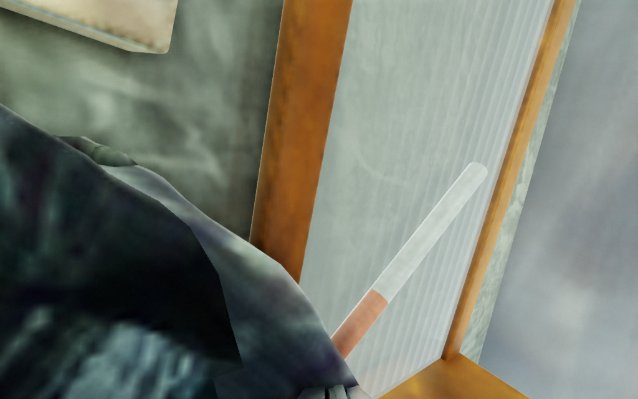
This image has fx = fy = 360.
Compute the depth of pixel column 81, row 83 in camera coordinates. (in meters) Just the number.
0.09
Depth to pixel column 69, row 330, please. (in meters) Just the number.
0.06
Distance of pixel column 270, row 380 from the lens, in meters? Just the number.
0.07
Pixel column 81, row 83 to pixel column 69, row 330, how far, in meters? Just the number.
0.06
